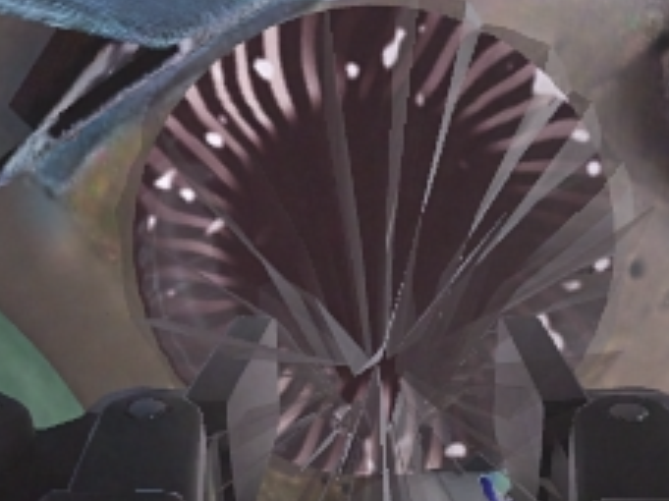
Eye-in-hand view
I need to know which is nearer the camera, the surface at (195, 1) or the surface at (119, 481).
surface at (119, 481)
Given 130 mm, is the surface at (187, 455) nearer the camera than that? Reply YES or NO.
YES
The surface at (184, 51) nearer to the lens than the surface at (649, 440)? Reply YES or NO.
NO
